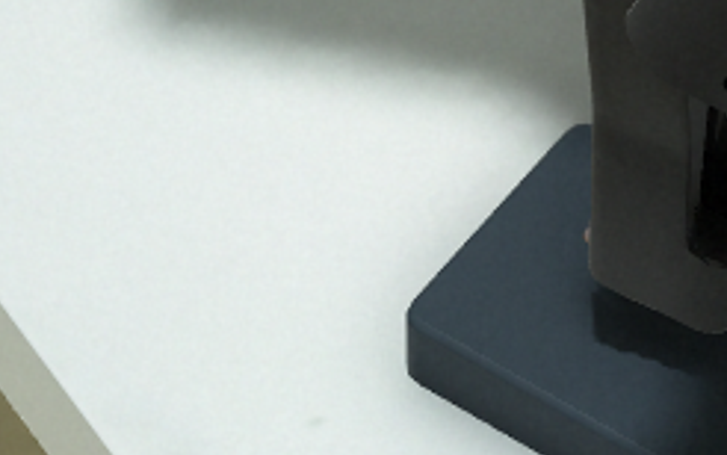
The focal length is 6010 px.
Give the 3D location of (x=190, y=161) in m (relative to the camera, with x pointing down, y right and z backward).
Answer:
(-0.007, -0.018, -0.635)

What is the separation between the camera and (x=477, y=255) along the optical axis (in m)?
0.614

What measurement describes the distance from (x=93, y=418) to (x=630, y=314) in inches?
2.21

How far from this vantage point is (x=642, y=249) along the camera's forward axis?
581 mm

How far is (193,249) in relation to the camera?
24.71 inches

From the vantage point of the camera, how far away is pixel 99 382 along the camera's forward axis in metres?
0.617

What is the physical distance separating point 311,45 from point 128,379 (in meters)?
0.048

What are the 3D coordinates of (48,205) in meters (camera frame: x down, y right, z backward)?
(-0.002, -0.033, -0.632)

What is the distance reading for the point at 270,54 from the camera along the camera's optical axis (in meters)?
0.644

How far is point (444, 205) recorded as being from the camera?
63.1cm

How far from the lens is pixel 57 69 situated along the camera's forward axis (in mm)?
643

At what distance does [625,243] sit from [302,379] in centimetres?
5.0

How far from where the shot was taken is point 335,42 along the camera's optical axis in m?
0.644

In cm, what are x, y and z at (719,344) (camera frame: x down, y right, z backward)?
(1.2, 3.6, -60.7)

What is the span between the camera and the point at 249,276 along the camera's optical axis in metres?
0.626
